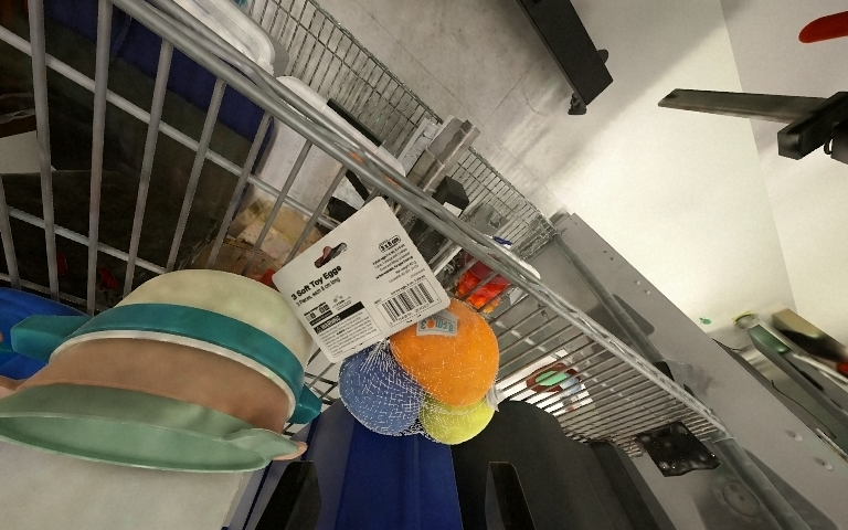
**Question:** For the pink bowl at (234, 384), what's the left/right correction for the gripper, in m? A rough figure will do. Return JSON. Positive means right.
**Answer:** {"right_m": -0.09}

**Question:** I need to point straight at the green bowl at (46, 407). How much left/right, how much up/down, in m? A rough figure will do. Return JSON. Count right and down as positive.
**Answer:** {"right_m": -0.13, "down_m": -0.01}

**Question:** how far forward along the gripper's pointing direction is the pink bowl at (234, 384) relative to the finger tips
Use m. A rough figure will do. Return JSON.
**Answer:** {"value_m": 0.05}

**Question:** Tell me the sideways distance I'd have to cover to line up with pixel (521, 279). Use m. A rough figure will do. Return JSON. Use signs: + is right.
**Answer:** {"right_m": 0.08}

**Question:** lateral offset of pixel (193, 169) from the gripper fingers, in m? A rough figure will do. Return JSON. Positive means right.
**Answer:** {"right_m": -0.11}

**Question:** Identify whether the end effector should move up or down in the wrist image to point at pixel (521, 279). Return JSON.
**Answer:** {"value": "up"}

